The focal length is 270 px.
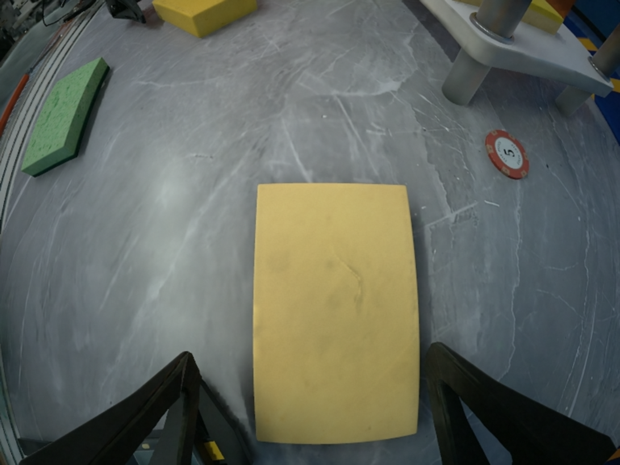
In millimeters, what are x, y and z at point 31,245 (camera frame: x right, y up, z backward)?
(-226, -11, -134)

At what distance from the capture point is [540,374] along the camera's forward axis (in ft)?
0.355

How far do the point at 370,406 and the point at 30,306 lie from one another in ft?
0.790

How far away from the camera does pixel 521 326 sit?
118 millimetres

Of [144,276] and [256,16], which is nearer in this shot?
[144,276]

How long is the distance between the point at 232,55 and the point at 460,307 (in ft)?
0.772

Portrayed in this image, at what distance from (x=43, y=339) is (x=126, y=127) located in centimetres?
17.1

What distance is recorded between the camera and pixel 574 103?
5.91 inches

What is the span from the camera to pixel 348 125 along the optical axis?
15.4 cm

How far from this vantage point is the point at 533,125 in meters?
0.160

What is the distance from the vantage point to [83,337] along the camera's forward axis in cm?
11.7

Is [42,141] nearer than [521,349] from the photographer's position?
No

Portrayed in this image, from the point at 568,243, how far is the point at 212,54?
312 millimetres

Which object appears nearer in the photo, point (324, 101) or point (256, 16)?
point (324, 101)

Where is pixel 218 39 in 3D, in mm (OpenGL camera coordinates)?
(-81, 170, -185)

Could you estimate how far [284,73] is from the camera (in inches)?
6.61

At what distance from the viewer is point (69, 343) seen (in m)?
0.115
